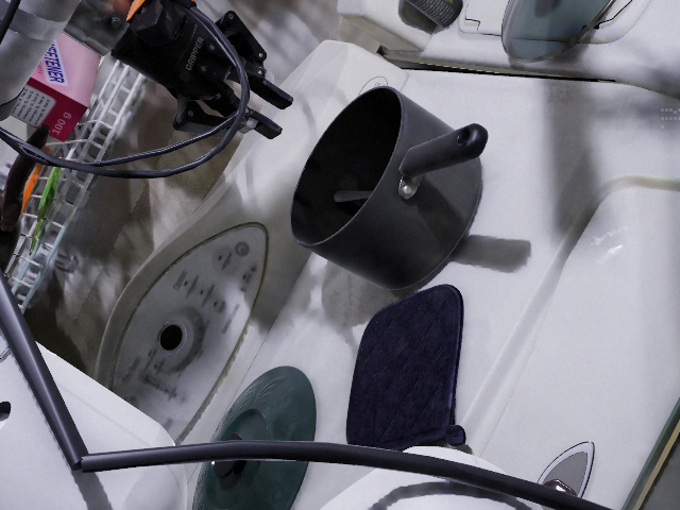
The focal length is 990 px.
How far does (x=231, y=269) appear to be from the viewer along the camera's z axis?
1241mm

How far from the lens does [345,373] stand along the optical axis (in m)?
1.046

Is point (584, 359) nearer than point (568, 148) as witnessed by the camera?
Yes

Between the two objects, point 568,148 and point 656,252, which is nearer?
point 656,252

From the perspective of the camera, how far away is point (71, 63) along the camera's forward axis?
1249 mm

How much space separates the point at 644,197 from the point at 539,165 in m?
0.119

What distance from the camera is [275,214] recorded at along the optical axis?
1247 millimetres

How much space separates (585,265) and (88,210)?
929 millimetres

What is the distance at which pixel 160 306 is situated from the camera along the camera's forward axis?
1.243 metres

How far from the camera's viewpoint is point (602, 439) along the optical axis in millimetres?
799

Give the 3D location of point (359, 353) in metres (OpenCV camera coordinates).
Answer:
(0.020, 0.102, 1.027)

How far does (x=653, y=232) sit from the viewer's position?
2.711 ft

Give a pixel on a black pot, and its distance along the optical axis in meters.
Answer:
[429, 222], 0.950 meters

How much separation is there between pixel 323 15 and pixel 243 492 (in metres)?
0.915

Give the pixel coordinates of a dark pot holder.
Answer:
[386,412]

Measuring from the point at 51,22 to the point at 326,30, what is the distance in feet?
3.146

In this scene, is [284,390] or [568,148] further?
[284,390]

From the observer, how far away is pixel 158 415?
1.240 metres

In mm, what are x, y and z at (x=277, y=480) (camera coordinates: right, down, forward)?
(-65, 235, 1030)
